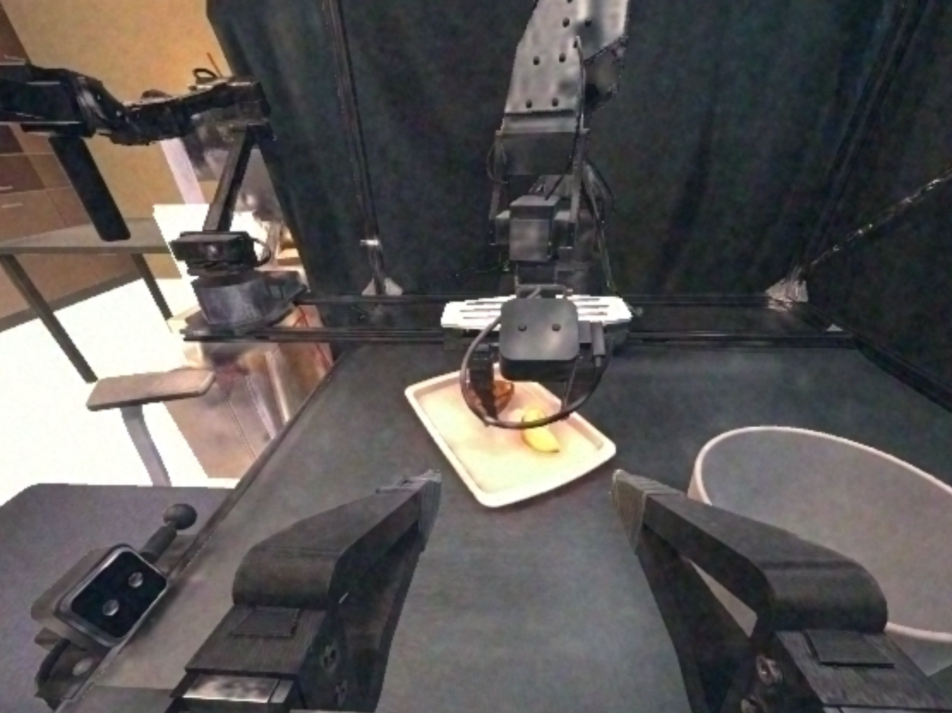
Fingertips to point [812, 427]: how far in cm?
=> 42
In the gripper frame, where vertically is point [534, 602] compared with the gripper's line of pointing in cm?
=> 14 down
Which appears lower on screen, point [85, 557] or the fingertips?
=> point [85, 557]
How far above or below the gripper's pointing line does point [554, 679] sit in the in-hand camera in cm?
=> 15 down
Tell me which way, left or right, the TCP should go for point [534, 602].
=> right
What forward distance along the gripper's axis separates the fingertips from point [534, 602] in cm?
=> 6
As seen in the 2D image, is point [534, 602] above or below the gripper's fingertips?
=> below
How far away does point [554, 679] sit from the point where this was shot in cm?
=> 22
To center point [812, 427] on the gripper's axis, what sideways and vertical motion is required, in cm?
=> 32 right / 10 down
